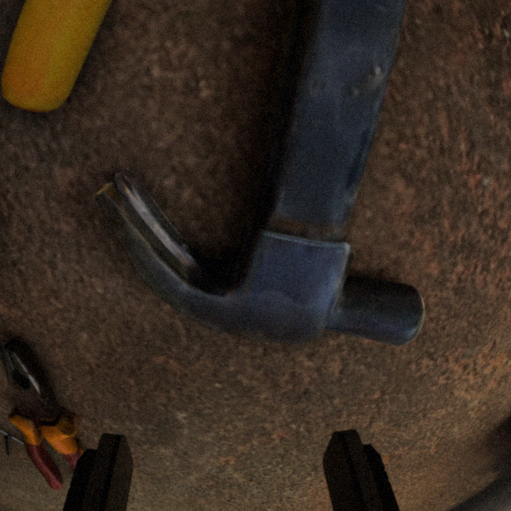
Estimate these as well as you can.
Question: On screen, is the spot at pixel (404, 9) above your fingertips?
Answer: Yes.

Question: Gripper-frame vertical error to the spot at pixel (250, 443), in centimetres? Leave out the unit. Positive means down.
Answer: 10

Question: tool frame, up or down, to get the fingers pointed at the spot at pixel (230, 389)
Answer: down

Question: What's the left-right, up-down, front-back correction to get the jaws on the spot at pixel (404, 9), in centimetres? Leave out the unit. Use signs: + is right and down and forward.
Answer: 5, -14, 3

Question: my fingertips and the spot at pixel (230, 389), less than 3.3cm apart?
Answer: No.

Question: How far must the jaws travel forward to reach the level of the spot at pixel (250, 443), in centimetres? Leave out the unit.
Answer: 7

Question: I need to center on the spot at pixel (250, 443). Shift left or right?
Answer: right

